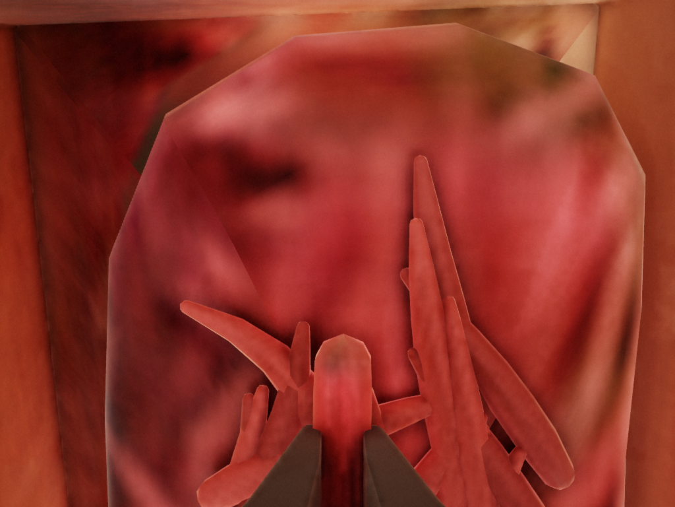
[request] Checking: how far is the red chili at <343, 434> from my camera right now?
[reply] 106 millimeters
[request] Estimate the distance that separates the point at <446, 89> and the red chili at <343, 434>.
[reply] 70 millimeters
[request] Quick check: how far is the point at <149, 37> from the point at <331, 5>?
[reply] 59 millimeters
[request] Could you check if the point at <149, 37> is closer to the camera than 400 millimeters?
[reply] yes
[request] Would you say the point at <335, 288> sits under 60 millimeters away from the camera?
[reply] no
[request] nearer the camera? the point at <331, 5> or the point at <31, 95>
[reply] the point at <331, 5>
